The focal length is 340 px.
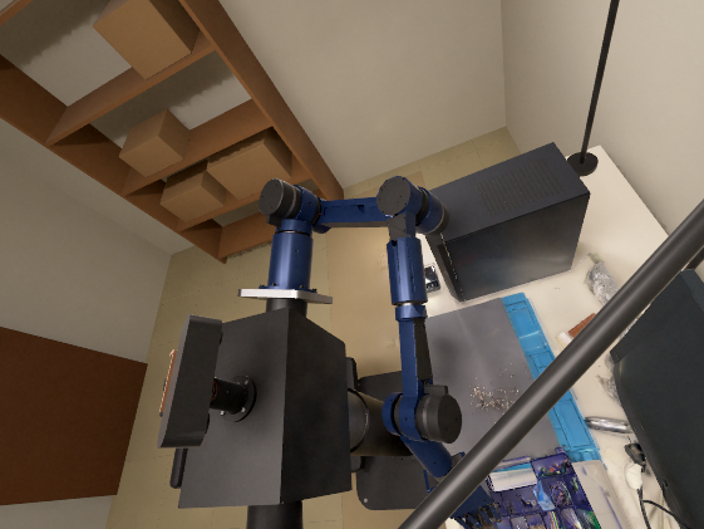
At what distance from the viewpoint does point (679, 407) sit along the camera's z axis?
0.55 m

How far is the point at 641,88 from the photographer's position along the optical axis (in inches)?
34.24

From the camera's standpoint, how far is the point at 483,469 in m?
0.18

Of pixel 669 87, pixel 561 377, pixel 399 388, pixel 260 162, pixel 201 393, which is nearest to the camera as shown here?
pixel 561 377

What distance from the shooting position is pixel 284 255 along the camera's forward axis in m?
0.71

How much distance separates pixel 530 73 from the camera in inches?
62.69

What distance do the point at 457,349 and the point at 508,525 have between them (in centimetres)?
41.2

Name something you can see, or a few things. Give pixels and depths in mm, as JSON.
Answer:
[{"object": "black computer case", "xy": [503, 220], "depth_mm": 733}, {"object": "small components", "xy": [517, 523], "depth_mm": 700}]

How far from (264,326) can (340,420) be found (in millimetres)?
251

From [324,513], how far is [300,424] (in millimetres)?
1487

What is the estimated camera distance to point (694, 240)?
163 mm

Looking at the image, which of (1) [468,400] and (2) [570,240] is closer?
(2) [570,240]

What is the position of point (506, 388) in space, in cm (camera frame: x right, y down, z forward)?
(41.2, 33.0, 89.3)

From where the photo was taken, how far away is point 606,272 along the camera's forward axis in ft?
2.92

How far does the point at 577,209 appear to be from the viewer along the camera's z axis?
72.4 centimetres

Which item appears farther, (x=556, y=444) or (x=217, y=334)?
(x=556, y=444)

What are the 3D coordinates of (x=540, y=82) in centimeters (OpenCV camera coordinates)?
(85.8, -83.2, 150.8)

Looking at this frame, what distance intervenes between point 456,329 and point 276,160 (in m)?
1.52
